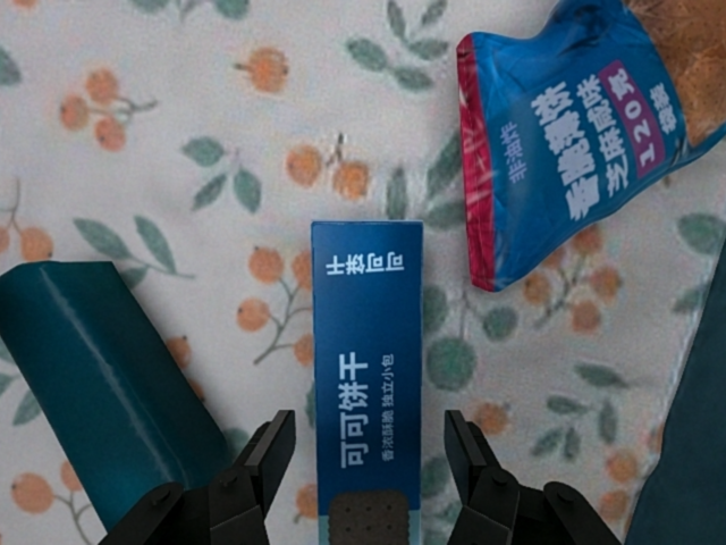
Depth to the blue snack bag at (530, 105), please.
The blue snack bag at (530, 105) sits about 123 mm away.
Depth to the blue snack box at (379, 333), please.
The blue snack box at (379, 333) sits about 125 mm away.
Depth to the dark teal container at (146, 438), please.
The dark teal container at (146, 438) sits about 149 mm away.
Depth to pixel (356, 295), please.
Pixel (356, 295) sits about 125 mm away.
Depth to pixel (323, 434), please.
Pixel (323, 434) sits about 131 mm away.
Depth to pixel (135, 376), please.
Pixel (135, 376) sits about 154 mm away.
